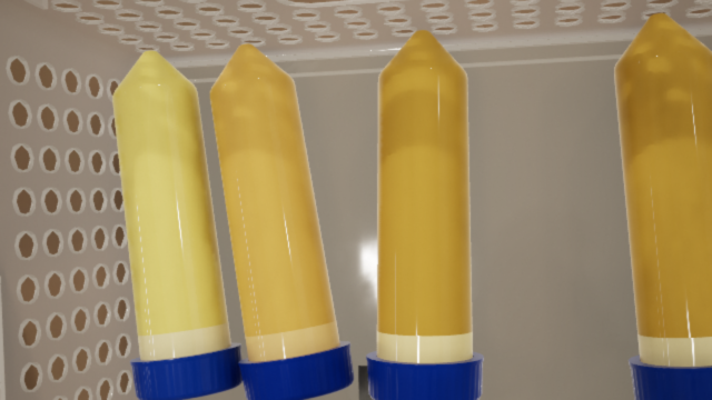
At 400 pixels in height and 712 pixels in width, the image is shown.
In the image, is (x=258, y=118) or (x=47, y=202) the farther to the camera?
(x=47, y=202)

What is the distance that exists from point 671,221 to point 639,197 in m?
0.011

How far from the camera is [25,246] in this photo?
297 mm

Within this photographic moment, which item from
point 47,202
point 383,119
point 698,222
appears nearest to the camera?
point 698,222

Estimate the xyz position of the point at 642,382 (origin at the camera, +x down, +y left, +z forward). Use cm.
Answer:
(5.0, -7.8, 22.7)

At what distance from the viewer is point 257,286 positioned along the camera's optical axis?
24.5cm

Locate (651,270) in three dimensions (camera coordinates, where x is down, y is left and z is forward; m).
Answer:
(0.019, -0.080, 0.226)

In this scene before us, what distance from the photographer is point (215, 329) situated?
0.255 m

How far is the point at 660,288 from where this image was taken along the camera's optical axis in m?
0.223

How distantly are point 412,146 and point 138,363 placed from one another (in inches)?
4.12

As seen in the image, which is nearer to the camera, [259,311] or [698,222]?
[698,222]

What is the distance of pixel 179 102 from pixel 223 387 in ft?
0.289

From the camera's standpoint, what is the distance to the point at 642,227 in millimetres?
228

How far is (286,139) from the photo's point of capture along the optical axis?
25.0 cm

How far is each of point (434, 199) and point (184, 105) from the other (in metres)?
0.085

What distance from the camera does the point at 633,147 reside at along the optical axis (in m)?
0.230

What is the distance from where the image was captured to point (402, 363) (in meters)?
0.232
